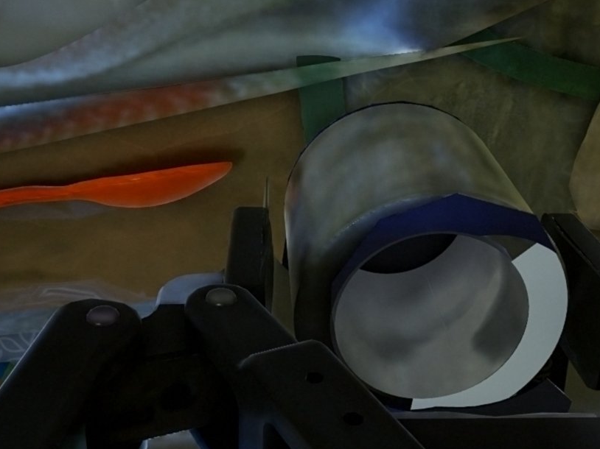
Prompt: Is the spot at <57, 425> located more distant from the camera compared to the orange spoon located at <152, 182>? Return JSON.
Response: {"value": false}

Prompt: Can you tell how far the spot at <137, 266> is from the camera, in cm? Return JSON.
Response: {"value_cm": 27}

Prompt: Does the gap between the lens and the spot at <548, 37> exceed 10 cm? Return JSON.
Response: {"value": true}

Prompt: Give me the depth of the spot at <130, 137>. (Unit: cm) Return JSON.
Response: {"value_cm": 25}

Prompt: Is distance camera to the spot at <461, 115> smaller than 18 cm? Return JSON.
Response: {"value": false}

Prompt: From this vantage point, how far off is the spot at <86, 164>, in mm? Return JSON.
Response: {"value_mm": 253}

